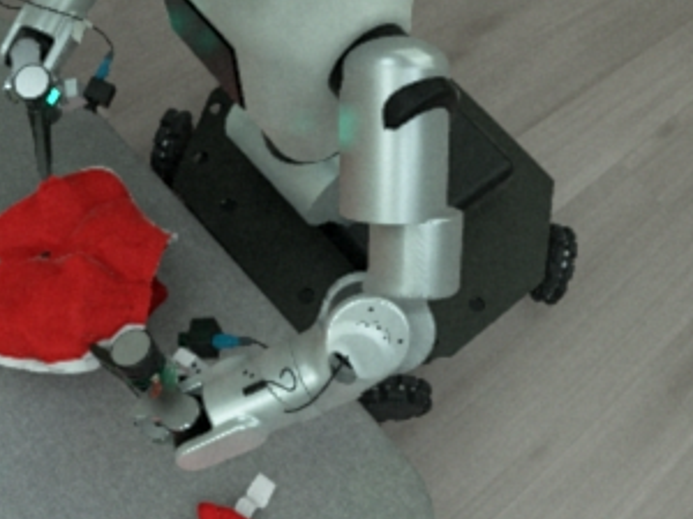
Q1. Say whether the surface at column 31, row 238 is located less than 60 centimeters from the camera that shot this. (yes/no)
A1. No.

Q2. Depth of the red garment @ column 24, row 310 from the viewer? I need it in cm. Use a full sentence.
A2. The estimated depth of the red garment @ column 24, row 310 from the camera is 75.0 centimeters.

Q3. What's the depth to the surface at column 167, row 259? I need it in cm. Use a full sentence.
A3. The distance from the camera to the surface at column 167, row 259 is 92.9 centimeters.

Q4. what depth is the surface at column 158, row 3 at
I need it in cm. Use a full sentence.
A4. The camera sees the surface at column 158, row 3 at a depth of 160.7 centimeters.

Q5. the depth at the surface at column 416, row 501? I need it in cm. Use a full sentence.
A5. The camera's distance to the surface at column 416, row 501 comes out to 86.5 centimeters.

